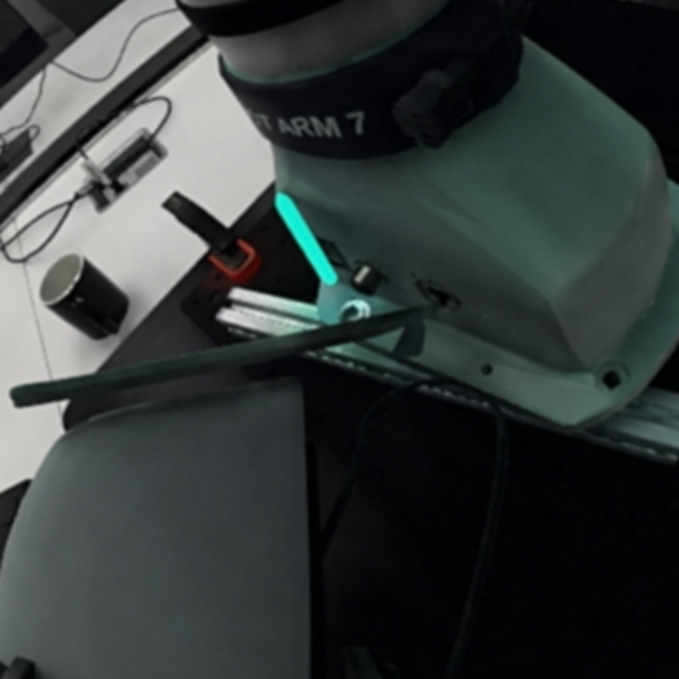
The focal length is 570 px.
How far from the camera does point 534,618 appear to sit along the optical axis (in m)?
0.230

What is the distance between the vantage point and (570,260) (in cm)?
19.6

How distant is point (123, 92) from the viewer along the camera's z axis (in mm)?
1135

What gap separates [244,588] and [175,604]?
1.9 centimetres

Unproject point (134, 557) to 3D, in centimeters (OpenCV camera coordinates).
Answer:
(-5.5, 6.2, 14.5)

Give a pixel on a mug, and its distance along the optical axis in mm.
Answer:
(63, 280), 702 mm

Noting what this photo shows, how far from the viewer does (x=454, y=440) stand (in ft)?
0.950

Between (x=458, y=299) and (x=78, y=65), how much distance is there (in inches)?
61.63

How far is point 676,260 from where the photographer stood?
236mm

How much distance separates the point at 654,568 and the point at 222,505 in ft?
0.643

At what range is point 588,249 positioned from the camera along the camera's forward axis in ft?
0.641

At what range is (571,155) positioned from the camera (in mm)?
196

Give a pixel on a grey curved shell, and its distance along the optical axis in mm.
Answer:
(139, 534), 151 mm

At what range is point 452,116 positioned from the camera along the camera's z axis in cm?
16.7

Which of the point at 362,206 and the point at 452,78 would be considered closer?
the point at 452,78

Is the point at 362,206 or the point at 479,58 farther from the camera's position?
the point at 362,206

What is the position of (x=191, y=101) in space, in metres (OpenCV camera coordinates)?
(-0.257, -0.434, 0.947)

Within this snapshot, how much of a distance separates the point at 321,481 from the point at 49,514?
0.189 metres
